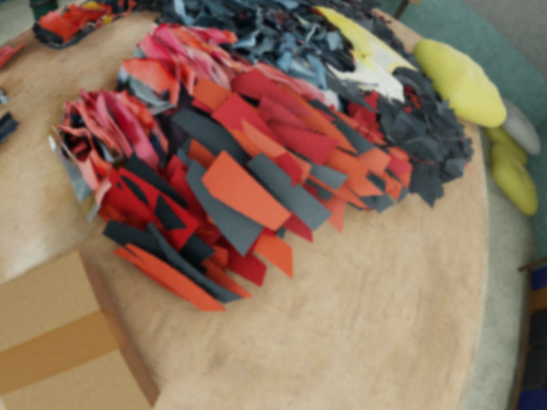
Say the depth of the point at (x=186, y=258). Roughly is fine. 35cm
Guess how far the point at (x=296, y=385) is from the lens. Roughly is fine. 37cm
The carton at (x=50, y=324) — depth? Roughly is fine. 23cm
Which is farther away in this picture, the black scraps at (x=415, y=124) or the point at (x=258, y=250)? the black scraps at (x=415, y=124)
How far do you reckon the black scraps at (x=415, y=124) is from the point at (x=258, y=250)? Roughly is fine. 51cm
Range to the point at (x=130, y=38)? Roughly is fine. 60cm
